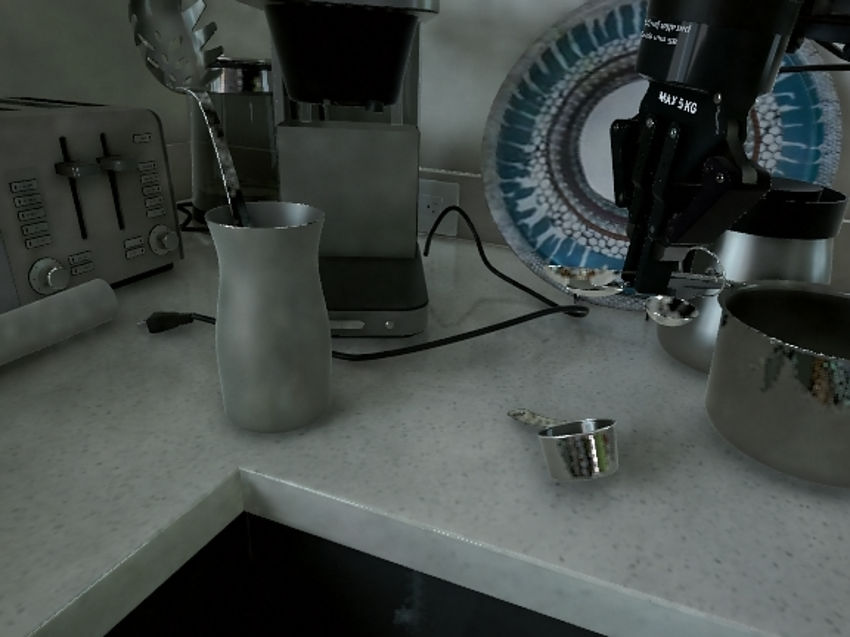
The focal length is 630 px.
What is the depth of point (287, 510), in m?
0.430
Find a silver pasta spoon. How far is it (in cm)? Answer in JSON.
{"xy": [171, 21], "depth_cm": 48.2}
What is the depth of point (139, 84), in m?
1.038
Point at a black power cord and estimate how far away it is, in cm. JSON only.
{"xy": [498, 328], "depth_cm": 59.2}
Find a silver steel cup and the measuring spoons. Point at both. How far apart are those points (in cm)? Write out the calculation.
Silver steel cup: pixel (275, 283), depth: about 43.2 cm
Measuring spoons: pixel (666, 305), depth: about 37.8 cm
Difference across the image: about 25.2 cm
Depth difference = 43.2 - 37.8 = 5.4 cm
Distance = sqrt(difference across the image^2 + depth difference^2) = sqrt(25.2^2 + 5.4^2) = 25.8 cm
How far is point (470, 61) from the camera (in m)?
0.929
